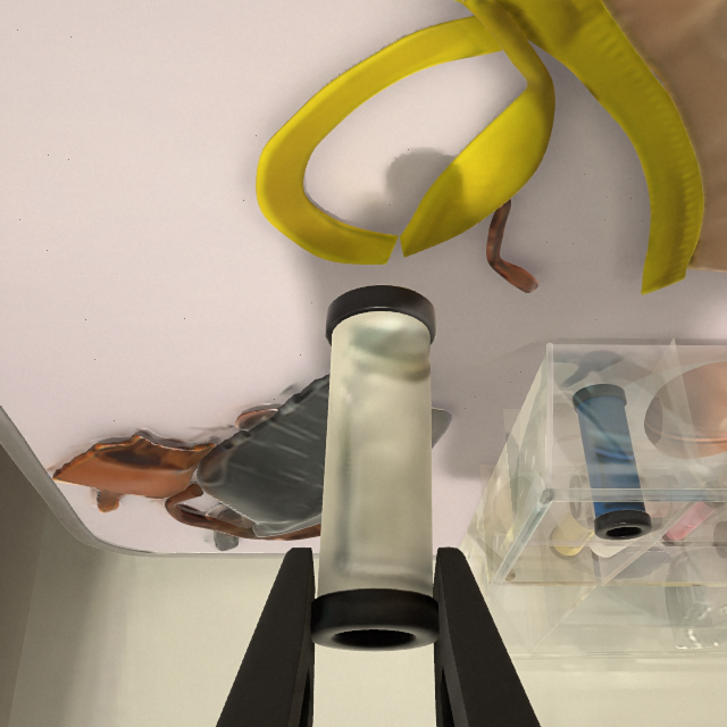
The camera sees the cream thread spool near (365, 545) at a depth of 4.5 inches.
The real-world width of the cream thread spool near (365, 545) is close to 0.6 inches.
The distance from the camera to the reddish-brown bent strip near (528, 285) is 9.4 inches.
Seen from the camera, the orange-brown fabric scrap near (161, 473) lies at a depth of 13.8 inches.
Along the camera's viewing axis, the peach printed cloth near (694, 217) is 8.2 inches out.
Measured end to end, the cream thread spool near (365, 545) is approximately 2.2 inches.
